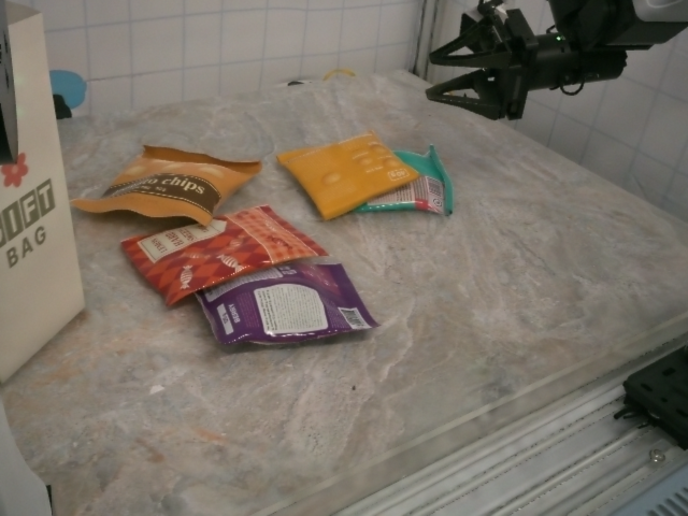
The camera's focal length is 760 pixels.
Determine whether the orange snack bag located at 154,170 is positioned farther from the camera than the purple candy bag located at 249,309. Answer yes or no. yes
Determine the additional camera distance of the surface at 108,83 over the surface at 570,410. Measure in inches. 15.8
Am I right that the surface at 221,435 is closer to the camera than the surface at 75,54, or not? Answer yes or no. yes
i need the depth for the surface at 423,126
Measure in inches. 44.0
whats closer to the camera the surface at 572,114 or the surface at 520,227 surface at 520,227
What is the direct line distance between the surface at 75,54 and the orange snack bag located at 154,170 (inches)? 10.9
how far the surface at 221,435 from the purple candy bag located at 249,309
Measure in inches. 4.9
